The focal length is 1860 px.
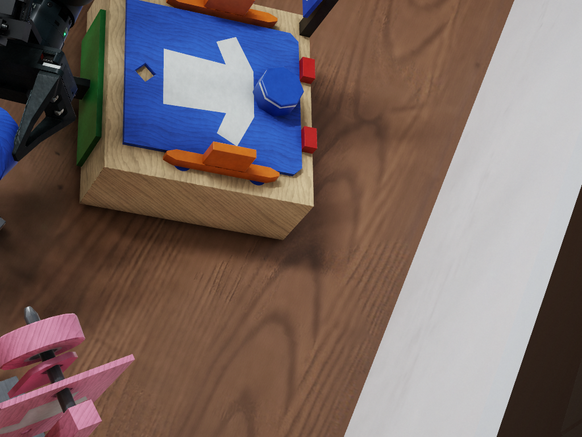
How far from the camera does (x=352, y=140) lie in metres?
2.041

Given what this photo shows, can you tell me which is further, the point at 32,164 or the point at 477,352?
the point at 32,164

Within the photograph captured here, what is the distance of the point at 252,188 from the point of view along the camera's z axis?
1.861 metres

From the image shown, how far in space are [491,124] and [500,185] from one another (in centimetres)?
18.5

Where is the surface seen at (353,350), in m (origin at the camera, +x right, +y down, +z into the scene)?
(0.064, 0.136, 1.921)

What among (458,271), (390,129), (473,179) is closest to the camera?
(458,271)

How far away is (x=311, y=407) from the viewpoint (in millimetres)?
1871

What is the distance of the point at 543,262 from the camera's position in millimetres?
1591

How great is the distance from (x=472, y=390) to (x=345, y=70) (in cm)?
61.4

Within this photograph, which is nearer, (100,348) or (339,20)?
(100,348)

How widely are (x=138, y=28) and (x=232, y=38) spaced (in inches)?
4.03

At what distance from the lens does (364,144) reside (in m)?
2.046

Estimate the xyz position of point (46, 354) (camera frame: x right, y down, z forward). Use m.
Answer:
(-0.199, 0.110, 1.510)

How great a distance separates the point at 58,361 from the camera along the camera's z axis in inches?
59.13

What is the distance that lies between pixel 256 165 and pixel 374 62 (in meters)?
0.301

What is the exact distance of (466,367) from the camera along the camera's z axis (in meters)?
1.608

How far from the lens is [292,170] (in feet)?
6.180

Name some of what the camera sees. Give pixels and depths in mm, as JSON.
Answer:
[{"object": "blue cylinder", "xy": [281, 95], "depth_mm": 1887}, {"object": "wooden box", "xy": [182, 198], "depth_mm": 1861}, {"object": "pink disc", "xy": [42, 337], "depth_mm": 1487}, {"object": "orange bar", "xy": [223, 164], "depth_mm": 1836}]
